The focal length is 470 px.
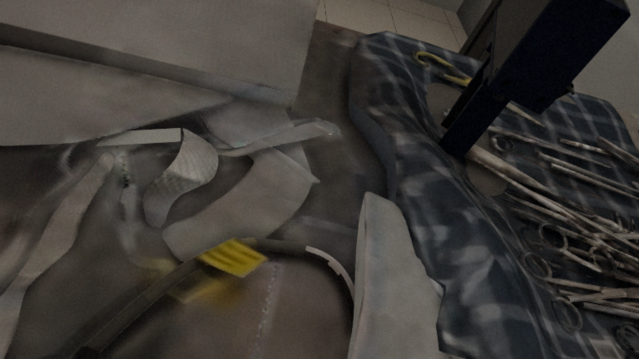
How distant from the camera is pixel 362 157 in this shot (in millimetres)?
416

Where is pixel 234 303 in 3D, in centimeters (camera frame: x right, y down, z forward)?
(-5.2, 7.5, 28.6)

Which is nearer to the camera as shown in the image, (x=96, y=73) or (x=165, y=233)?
(x=165, y=233)

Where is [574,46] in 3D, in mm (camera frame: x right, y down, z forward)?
(163, -85, 302)

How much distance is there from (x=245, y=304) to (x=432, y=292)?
11.9 cm

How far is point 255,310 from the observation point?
0.288 m

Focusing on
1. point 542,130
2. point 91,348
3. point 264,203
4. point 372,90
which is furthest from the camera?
point 542,130

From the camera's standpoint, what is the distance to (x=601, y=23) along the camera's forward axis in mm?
290

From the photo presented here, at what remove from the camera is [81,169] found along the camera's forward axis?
31.2cm

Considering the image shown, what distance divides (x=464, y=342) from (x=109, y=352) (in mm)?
202

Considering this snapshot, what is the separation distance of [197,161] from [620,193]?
0.452 metres

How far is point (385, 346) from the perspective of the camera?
0.844 feet

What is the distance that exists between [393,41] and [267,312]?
39.1 centimetres

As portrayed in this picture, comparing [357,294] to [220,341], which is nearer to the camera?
[220,341]

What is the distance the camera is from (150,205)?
0.305 metres

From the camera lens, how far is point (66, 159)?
313mm

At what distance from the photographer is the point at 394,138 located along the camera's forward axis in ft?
1.329
